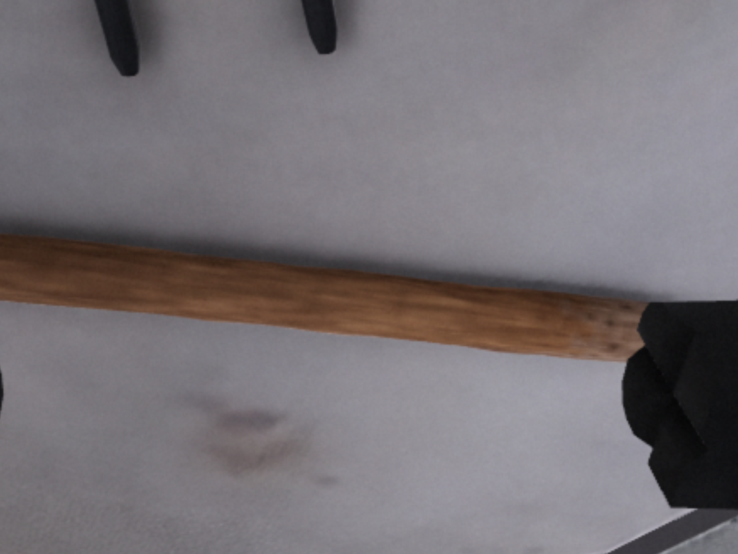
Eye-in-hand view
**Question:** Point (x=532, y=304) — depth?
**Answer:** 27.7 centimetres

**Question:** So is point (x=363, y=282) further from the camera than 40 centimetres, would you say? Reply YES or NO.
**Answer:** NO

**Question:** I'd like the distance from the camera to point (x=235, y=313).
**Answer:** 25.9 centimetres

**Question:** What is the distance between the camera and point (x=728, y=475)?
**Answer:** 7.9 centimetres

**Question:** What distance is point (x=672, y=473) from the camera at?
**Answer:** 8.1 centimetres

